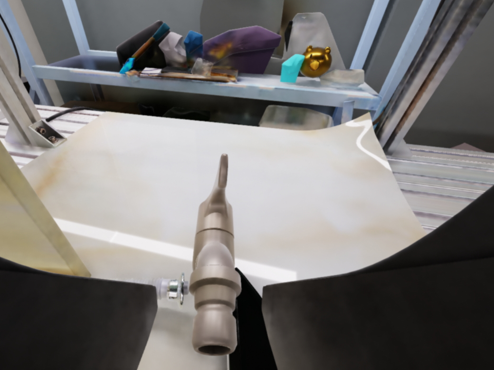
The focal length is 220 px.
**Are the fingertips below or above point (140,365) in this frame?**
above

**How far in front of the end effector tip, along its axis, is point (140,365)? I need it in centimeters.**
3.3 cm

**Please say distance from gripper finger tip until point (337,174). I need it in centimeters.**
28.3 cm

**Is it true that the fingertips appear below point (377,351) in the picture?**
no

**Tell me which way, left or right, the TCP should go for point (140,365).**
left

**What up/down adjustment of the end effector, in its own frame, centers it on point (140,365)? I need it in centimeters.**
down: 8.5 cm

